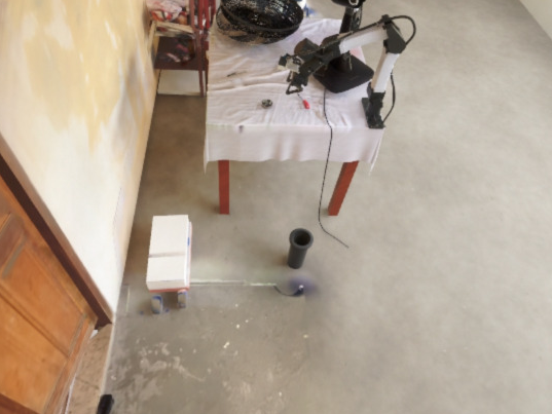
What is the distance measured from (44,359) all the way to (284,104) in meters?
1.39

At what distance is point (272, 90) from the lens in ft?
6.21

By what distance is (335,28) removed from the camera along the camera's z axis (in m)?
2.25

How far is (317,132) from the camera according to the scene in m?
1.82

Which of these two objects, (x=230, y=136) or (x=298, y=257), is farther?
(x=298, y=257)

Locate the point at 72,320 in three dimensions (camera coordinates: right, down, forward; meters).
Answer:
(-0.811, 0.449, 1.624)

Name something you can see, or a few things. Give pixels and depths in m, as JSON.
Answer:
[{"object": "pale pink bag", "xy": [151, 3], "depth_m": 2.523}, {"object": "dark grey cylinder", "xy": [304, 239], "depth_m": 2.140}, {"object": "white box", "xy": [174, 267], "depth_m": 2.003}, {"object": "black electrical accessory", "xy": [105, 403], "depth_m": 1.745}]

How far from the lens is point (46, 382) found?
152.1 cm

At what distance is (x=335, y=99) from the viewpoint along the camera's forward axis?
74.80 inches

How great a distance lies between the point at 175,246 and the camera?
6.793ft

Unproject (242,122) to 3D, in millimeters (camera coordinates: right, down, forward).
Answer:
(-146, -367, 1747)

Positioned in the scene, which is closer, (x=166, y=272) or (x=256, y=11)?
(x=166, y=272)

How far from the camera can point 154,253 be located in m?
2.04

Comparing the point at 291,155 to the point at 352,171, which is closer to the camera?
the point at 291,155

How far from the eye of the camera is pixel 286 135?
5.977 feet

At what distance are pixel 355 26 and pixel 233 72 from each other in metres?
0.72

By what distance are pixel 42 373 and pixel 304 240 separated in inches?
50.12

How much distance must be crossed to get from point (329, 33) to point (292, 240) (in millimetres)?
1160
